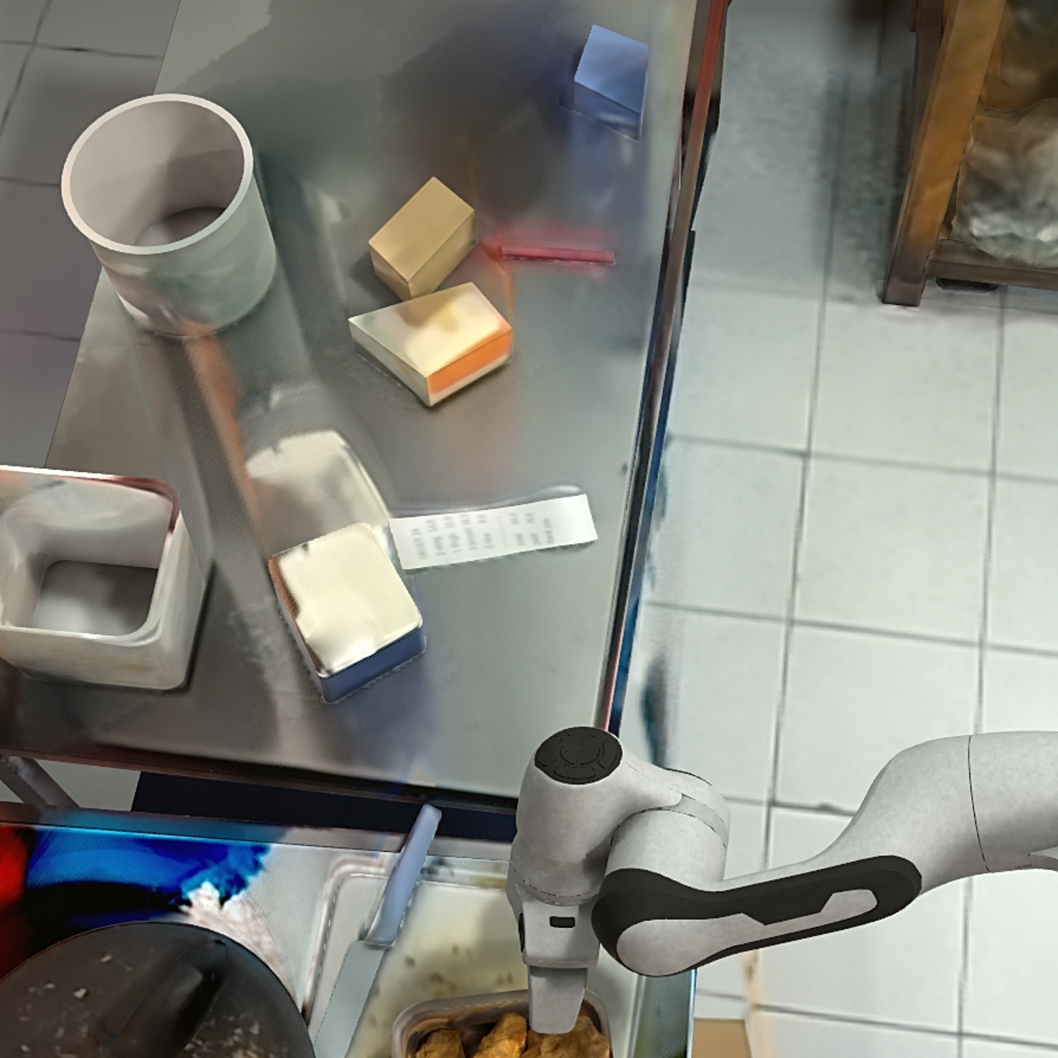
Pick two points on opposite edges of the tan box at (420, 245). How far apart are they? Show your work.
Real size: about 12.9 cm
Edge pixels: (384, 282), (464, 202)
Apparent size = sqrt((464 - 384)^2 + (282 - 202)^2) = 113 px
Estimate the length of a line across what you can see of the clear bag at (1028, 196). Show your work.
Real size: about 25.4 cm
Edge pixels: (1020, 259), (1043, 99)
Apparent size = sqrt((1043 - 1020)^2 + (259 - 99)^2) = 162 px
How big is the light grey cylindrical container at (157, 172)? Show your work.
Real size: about 25.8 cm
Edge pixels: (116, 107), (244, 316)
Apparent size = sqrt((244 - 116)^2 + (316 - 107)^2) = 245 px
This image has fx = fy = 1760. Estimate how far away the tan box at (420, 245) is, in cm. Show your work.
Distance from the camera = focal length * real size / apparent size = 1760 * 12.9 / 113 = 200.9 cm
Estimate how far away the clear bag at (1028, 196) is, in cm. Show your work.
Distance from the camera = focal length * real size / apparent size = 1760 * 25.4 / 162 = 276.0 cm
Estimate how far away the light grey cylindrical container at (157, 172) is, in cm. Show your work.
Distance from the camera = focal length * real size / apparent size = 1760 * 25.8 / 245 = 185.3 cm
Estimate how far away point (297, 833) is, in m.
1.752
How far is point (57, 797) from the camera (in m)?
1.987
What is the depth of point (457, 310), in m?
1.935
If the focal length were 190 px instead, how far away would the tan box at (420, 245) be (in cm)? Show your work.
Distance from the camera = focal length * real size / apparent size = 190 * 12.9 / 113 = 21.7 cm
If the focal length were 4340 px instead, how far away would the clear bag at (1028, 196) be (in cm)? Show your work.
Distance from the camera = focal length * real size / apparent size = 4340 * 25.4 / 162 = 680.5 cm
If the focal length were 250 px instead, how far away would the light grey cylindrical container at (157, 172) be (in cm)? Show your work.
Distance from the camera = focal length * real size / apparent size = 250 * 25.8 / 245 = 26.3 cm
